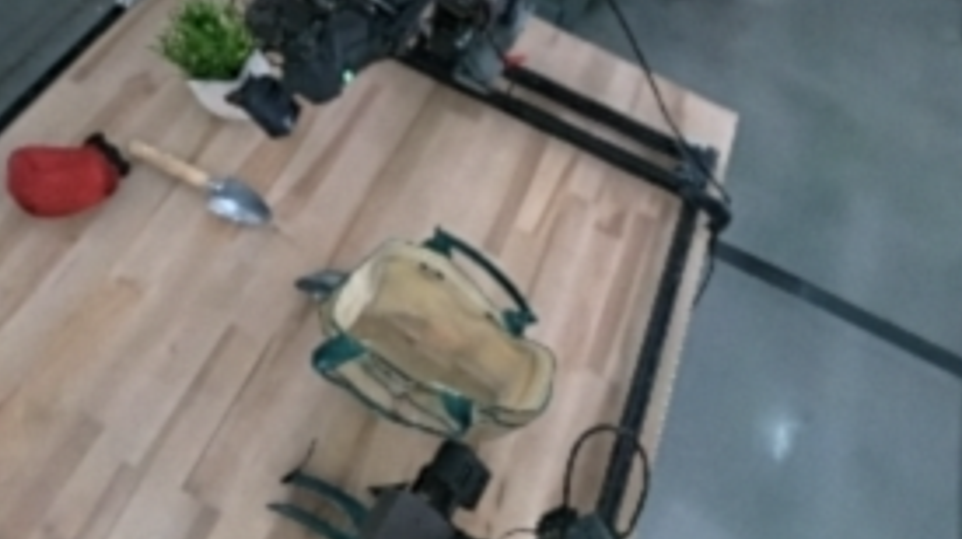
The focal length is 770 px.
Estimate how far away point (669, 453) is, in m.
1.74
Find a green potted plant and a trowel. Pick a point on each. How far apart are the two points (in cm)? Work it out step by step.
Green potted plant: pixel (204, 29), depth ≈ 81.4 cm
Trowel: pixel (243, 208), depth ≈ 82.8 cm
Difference in the image plane ≈ 19.3 cm
Depth difference = 82.8 - 81.4 = 1.4 cm
Straight-line distance = sqrt(difference in the image plane^2 + depth difference^2) = sqrt(19.3^2 + 1.4^2) = 19.4 cm
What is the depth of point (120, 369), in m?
0.72
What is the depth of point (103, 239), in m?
0.78
